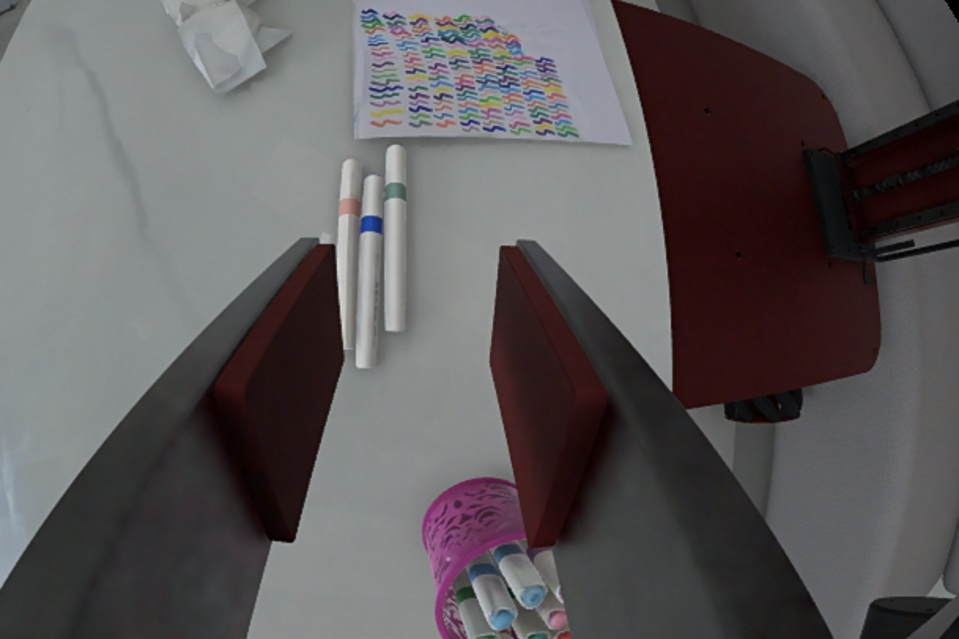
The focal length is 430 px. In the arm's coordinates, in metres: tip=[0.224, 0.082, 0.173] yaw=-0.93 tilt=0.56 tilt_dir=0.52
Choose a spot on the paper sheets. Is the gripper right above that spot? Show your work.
Paper sheets: at (509, 57)
Going straight down, the gripper lands at: (397, 339)
Gap right in the picture ≈ 0.082 m
Gap up in the picture ≈ 0.227 m
Picture right, in the arm's axes = (cos(yaw), sin(yaw)) = (cos(-0.93), sin(-0.93)) = (0.598, -0.802)
Picture up, in the arm's axes = (-sin(yaw), cos(yaw)) = (0.802, 0.598)
Move = gap right * picture right + gap up * picture up = 0.082 * (0.598, -0.802) + 0.227 * (0.802, 0.598) = (0.231, 0.070) m
New position = tip + move = (0.224, 0.082) + (0.231, 0.070) = (0.455, 0.152) m
Distance to move = sqrt(0.231^2 + 0.070^2) = 0.241 m
Lined up (within 0.02 m)? 0.241 >= 0.02, so no
